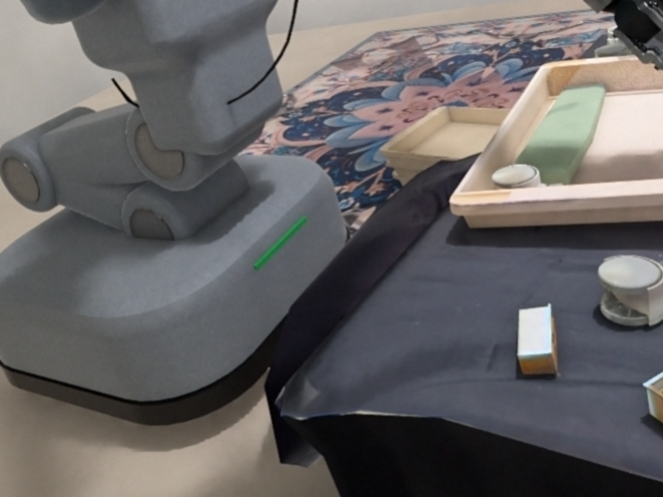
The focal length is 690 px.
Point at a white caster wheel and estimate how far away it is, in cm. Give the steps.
Position in the image: (628, 283)
Opposite edges: (635, 255), (635, 325)
Span in the image = 325 − 255 = 70 px
Real span ≈ 5.4 cm
Depth = focal length × real span ÷ span in the image = 690 × 5.4 ÷ 70 = 53.2 cm
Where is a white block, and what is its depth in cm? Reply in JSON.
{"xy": [539, 327], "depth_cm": 51.0}
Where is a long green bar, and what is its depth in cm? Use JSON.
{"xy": [568, 136], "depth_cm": 78.8}
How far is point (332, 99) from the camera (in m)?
2.528
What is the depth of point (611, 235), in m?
0.631
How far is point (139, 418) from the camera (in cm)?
107.2
